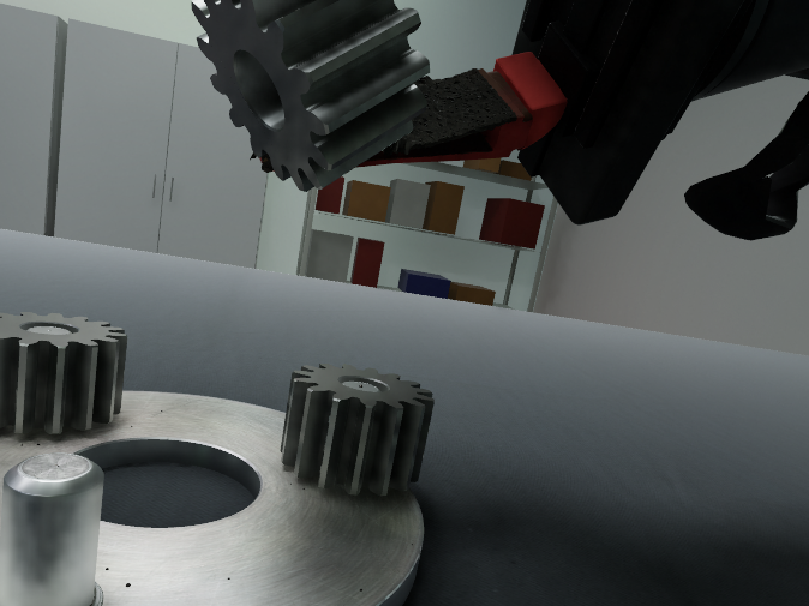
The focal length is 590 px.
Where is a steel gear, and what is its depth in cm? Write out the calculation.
Location: (329, 421)
Opposite edges: (285, 416), (425, 444)
Size in pixels = sqrt((425 - 285)^2 + (444 - 416)^2) = 143 px
True size ≈ 4.1 cm
Depth = focal length * true size / size in pixels = 590 * 4.1 / 143 = 16.9 cm
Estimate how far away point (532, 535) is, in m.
0.174
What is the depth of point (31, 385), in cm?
15.8
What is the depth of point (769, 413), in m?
0.416
